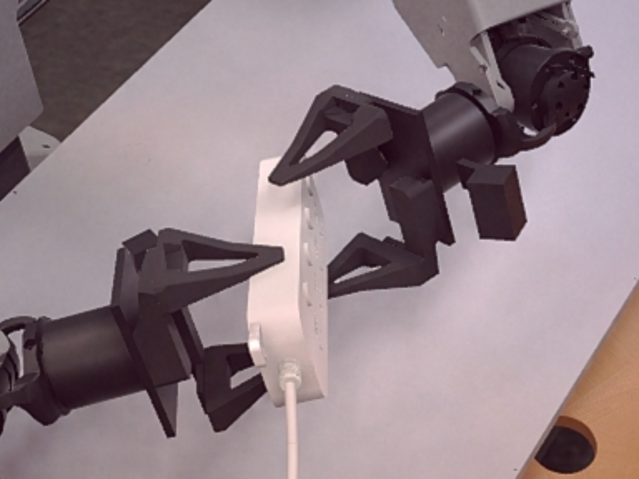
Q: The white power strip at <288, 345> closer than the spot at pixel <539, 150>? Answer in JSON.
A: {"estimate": true}
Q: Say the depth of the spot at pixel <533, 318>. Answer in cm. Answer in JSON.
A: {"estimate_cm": 96.1}
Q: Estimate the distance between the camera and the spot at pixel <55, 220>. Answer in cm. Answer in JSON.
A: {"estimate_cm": 105.1}
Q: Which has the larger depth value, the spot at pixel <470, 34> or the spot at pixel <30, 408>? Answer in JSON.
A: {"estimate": "spot at pixel <470, 34>"}
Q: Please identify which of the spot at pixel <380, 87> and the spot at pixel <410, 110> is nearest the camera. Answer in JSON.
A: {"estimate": "spot at pixel <410, 110>"}
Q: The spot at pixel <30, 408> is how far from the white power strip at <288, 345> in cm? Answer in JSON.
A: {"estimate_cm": 16.5}
